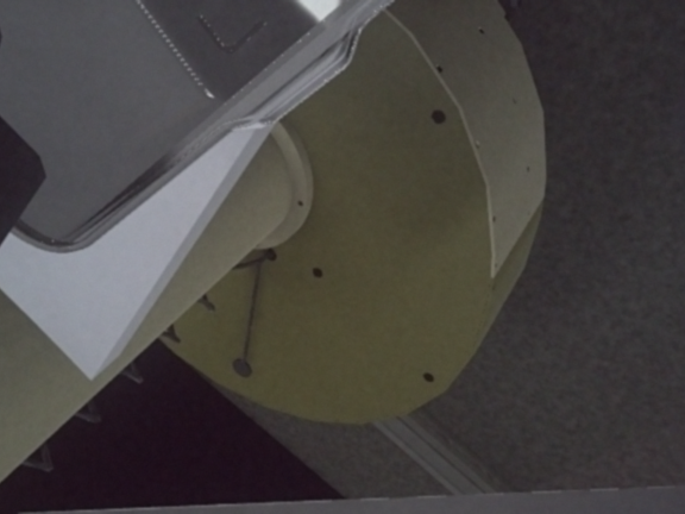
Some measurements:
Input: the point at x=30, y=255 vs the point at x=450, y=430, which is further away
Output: The point at x=450, y=430
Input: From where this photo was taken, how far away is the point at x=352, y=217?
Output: 742 mm
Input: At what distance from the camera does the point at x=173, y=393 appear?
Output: 1562 mm
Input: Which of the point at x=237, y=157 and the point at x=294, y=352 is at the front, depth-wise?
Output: The point at x=237, y=157
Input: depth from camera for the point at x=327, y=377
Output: 890 mm
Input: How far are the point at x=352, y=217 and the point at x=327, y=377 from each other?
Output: 235 mm
